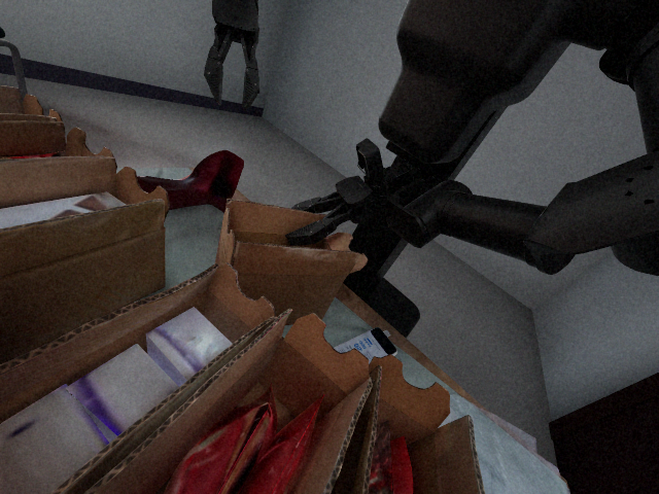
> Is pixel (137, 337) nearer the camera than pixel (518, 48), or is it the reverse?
pixel (137, 337)
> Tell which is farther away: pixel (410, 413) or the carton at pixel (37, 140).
the carton at pixel (37, 140)
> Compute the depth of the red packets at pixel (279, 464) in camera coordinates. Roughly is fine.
~24 cm
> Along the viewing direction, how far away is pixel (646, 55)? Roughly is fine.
~30 cm
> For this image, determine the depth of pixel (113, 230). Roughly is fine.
~32 cm
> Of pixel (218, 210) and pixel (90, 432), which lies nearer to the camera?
pixel (90, 432)
